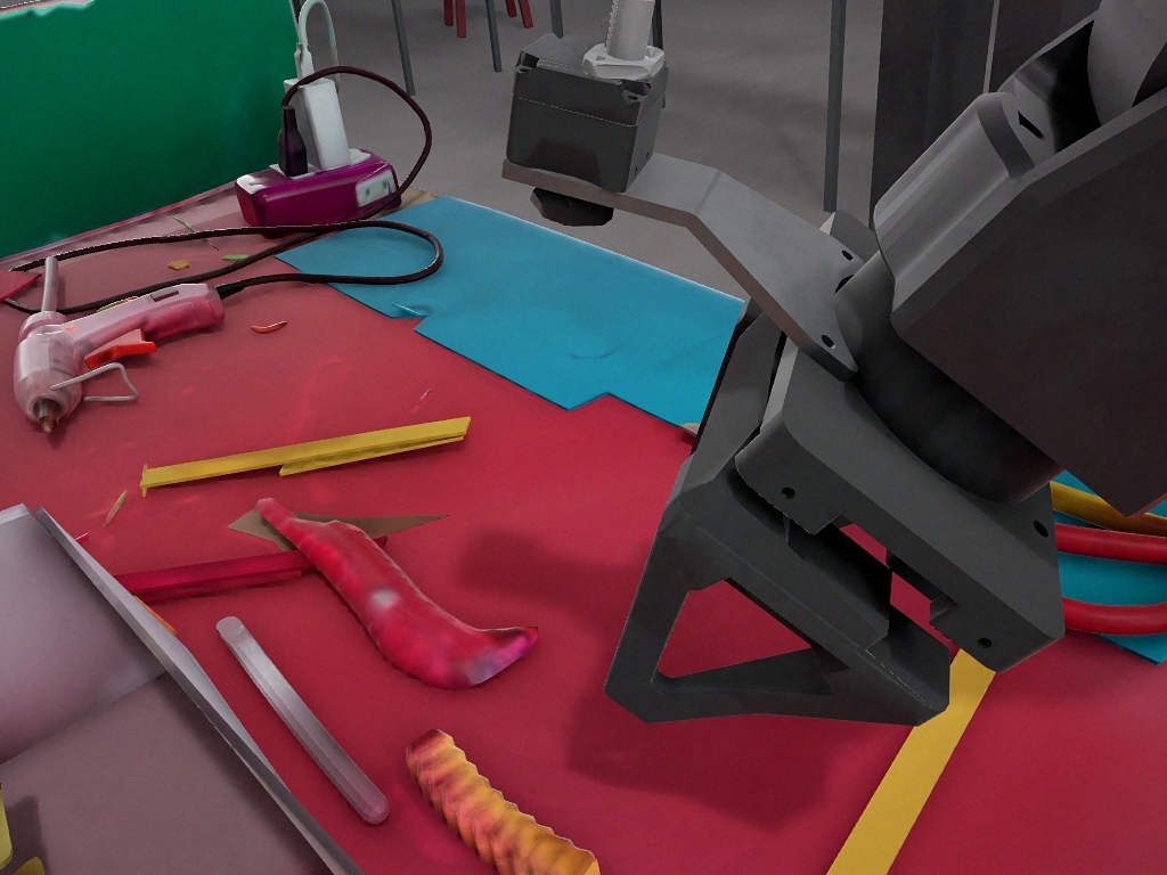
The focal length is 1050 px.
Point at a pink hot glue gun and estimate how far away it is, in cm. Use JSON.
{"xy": [49, 400], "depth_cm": 50.6}
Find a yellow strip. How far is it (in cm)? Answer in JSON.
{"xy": [367, 441], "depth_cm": 46.5}
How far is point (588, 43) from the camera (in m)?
0.207
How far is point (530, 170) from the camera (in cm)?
20.4
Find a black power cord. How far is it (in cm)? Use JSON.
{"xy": [288, 150], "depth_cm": 70.7}
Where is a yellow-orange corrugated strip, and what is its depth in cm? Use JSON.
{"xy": [498, 825], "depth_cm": 28.6}
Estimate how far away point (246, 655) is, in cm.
35.8
